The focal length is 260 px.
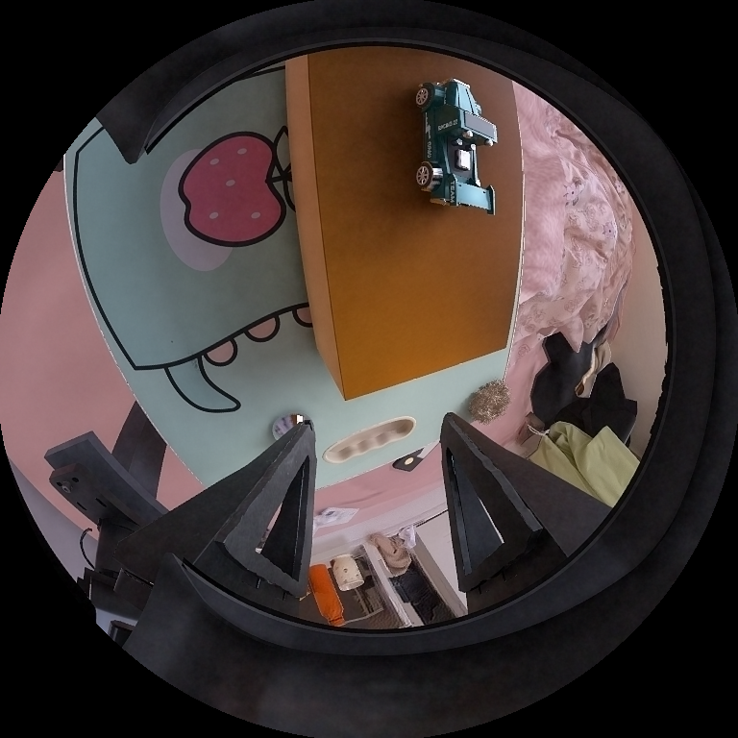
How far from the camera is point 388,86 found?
6.2cm

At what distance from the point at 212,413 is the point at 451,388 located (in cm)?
24.3

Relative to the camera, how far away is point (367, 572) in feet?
2.293

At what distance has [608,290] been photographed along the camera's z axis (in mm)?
615

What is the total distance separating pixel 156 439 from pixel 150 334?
0.238 metres

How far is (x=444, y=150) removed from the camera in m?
0.075

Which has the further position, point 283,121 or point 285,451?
point 283,121

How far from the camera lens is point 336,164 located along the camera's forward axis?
0.078 meters

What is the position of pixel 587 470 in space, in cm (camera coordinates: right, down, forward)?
(79.0, 36.7, 63.9)

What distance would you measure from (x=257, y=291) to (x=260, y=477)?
133mm

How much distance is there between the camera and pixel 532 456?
83.5 cm

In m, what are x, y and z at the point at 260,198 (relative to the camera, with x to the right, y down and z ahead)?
(-0.067, -0.105, 0.124)

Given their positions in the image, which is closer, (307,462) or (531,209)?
(307,462)

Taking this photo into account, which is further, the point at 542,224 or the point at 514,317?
the point at 542,224

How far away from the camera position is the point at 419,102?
0.067 meters

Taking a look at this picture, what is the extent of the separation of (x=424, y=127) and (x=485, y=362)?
0.260 metres

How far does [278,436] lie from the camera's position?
0.207 m
